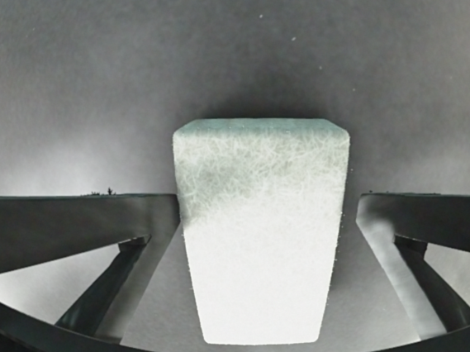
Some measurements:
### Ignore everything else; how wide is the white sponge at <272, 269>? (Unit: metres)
0.056 m

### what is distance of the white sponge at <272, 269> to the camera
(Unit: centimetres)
9.8 cm

